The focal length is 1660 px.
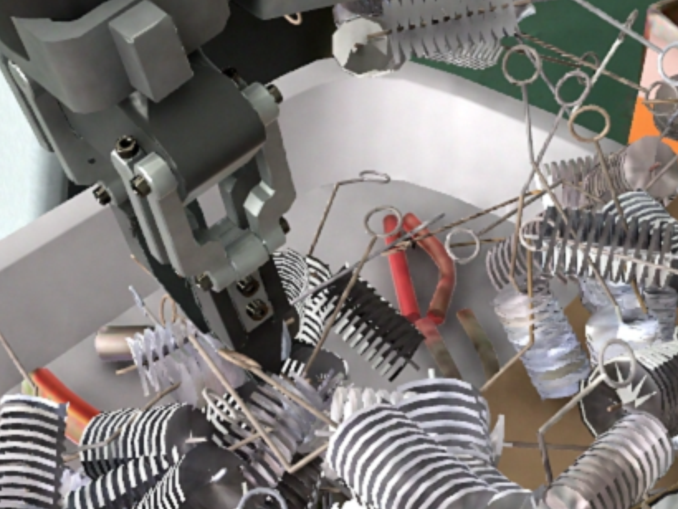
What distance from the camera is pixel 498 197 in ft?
2.276

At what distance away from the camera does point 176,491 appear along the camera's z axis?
448 mm

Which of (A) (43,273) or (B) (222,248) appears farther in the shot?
(A) (43,273)

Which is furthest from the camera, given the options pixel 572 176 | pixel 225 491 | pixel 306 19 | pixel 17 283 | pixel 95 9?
pixel 306 19

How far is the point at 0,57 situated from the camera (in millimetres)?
434

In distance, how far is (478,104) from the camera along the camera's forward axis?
704 millimetres

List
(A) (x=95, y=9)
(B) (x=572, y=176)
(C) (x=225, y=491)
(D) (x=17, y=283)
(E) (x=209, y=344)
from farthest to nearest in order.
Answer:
(B) (x=572, y=176)
(D) (x=17, y=283)
(E) (x=209, y=344)
(C) (x=225, y=491)
(A) (x=95, y=9)

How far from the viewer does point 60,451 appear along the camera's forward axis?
1.555 feet

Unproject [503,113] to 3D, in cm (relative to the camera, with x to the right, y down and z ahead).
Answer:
(6.9, -5.9, 69.7)

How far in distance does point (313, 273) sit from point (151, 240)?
0.156m

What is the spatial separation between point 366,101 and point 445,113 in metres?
0.036

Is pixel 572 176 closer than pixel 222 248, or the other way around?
pixel 222 248

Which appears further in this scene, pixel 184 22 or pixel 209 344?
pixel 209 344

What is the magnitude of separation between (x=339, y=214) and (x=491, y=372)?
0.118m

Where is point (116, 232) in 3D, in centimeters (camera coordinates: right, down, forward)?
(-8.6, -0.9, 64.1)

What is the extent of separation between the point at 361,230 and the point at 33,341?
147 mm

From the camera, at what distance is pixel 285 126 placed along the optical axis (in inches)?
27.68

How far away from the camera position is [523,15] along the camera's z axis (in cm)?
55.9

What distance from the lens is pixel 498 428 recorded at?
1.316ft

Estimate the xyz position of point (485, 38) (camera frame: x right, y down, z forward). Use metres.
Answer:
(0.044, -0.064, 0.494)

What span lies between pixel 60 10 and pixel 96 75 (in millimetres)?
16

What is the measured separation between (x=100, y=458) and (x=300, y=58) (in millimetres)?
440

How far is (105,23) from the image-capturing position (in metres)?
0.368
